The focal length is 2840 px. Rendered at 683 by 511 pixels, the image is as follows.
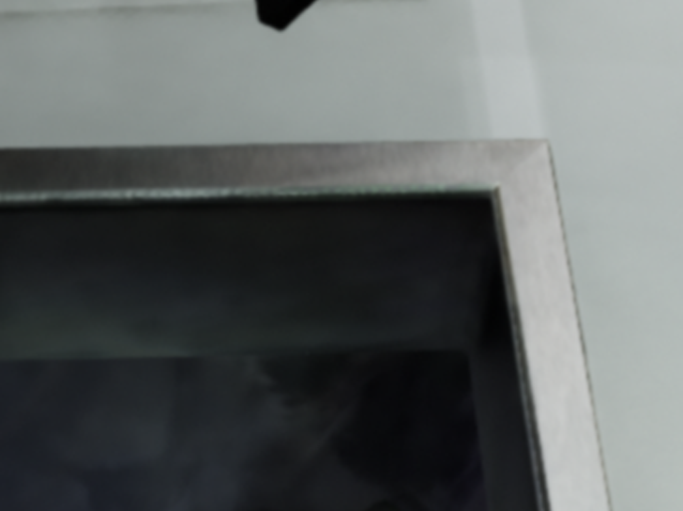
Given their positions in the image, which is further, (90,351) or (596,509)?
(90,351)

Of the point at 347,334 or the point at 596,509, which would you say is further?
the point at 347,334

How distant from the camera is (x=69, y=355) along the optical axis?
2.804ft

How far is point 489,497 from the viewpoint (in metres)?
0.83

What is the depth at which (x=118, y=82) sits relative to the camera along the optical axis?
2.705 ft

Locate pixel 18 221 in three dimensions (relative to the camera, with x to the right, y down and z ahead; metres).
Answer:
(-0.091, -0.010, 0.803)

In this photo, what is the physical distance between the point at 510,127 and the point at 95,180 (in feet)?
0.40

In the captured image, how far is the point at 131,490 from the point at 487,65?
9.44 inches

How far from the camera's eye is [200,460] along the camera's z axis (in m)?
1.01

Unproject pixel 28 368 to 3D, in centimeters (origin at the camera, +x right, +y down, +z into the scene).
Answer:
(-10.4, 3.8, 95.1)

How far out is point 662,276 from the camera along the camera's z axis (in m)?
0.79

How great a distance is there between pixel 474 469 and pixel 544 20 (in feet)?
0.72

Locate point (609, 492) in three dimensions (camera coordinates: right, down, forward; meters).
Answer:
(0.070, 0.062, 0.747)

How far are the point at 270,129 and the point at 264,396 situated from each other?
18.5 centimetres

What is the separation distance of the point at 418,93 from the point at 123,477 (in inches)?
8.97

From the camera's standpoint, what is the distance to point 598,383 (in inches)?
30.29

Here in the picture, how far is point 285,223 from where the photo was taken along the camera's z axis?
81.3cm

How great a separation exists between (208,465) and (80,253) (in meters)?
0.20

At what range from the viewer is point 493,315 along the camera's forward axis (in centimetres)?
82.2

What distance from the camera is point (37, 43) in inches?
32.73
